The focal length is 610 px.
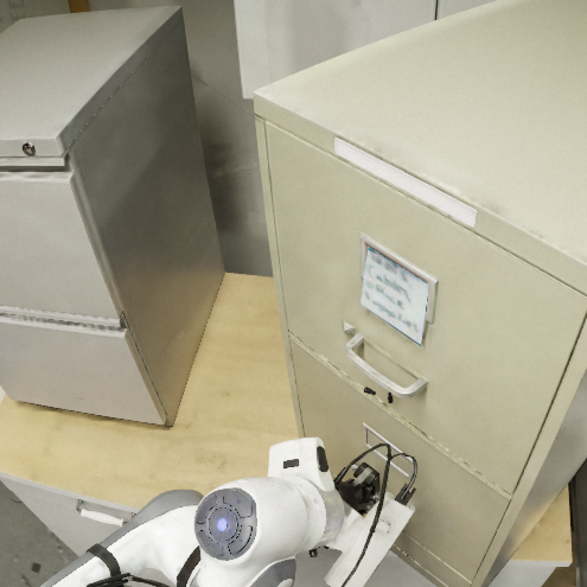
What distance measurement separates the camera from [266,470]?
113.7cm

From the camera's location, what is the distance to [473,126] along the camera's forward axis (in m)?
0.498

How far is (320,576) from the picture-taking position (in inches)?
49.06

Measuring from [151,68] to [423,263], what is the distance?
0.683 metres

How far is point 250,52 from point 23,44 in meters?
0.441

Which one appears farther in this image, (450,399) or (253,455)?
(253,455)

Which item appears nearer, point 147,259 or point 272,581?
point 272,581

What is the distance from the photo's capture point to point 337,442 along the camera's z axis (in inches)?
34.87

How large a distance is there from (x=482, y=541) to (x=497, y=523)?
0.075 meters

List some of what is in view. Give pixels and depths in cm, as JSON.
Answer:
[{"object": "paper note", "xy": [393, 281], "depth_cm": 54.3}]

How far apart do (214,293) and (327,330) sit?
784 mm

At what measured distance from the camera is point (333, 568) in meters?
0.657

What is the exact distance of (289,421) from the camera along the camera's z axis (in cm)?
121.1

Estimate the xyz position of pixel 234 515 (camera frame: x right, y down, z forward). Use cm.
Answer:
(-6.0, 20.4, 54.2)

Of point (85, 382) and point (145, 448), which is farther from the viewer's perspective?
point (145, 448)

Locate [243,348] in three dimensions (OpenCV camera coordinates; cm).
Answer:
(-11.2, 12.0, 135.6)

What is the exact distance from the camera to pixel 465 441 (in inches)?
23.90

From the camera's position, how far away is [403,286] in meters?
0.535
